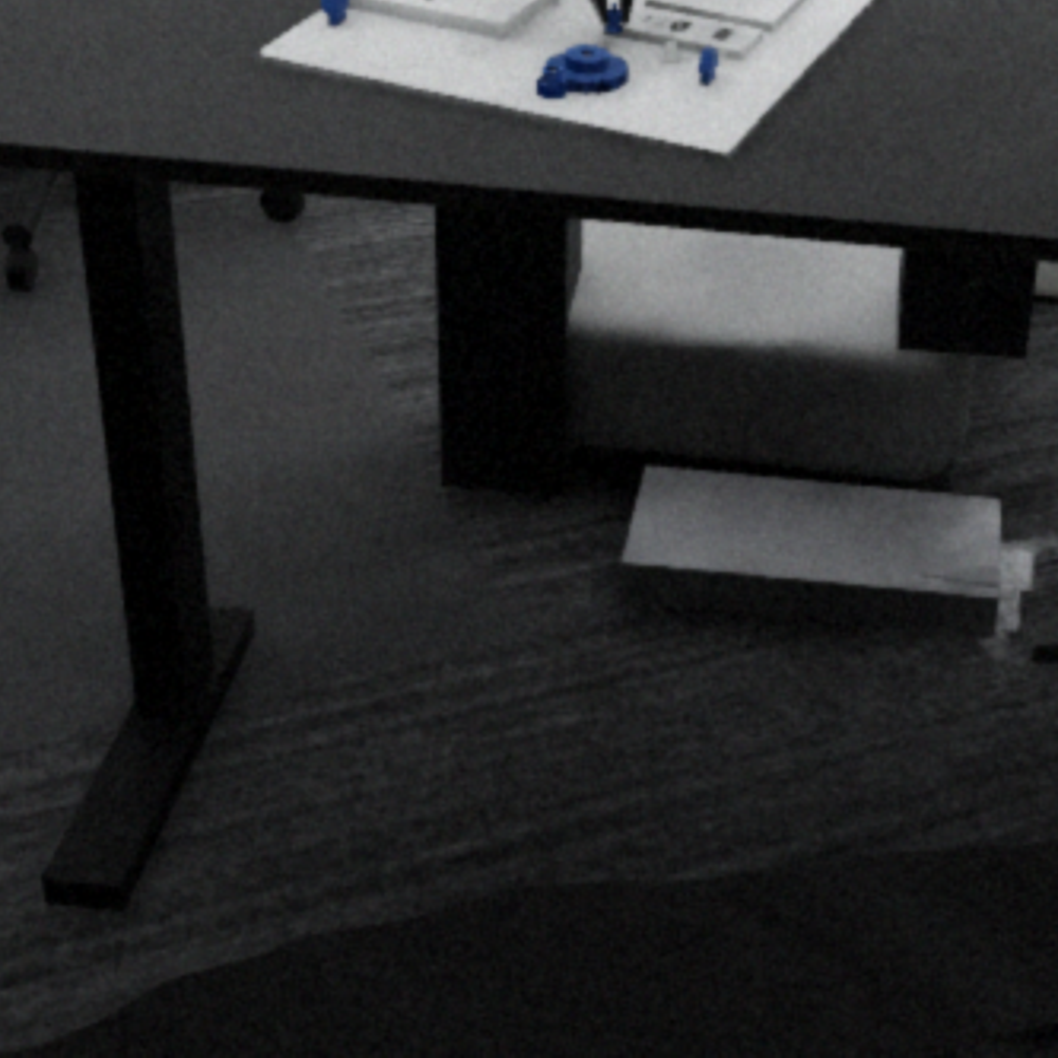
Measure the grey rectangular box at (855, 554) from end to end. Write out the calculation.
Actual span ≈ 39.8 cm
Opposite edges: (629, 533), (1000, 568)
Apparent span = √((1000 - 629)² + (568 - 533)²) = 373 px
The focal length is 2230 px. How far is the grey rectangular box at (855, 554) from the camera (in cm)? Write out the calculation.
Depth = focal length × actual span / apparent span = 2230 × 39.8 / 373 = 237.9 cm
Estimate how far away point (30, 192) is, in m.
2.860
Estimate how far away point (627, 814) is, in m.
2.094
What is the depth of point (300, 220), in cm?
306.2
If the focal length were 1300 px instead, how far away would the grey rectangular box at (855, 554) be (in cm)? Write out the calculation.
Depth = focal length × actual span / apparent span = 1300 × 39.8 / 373 = 138.7 cm
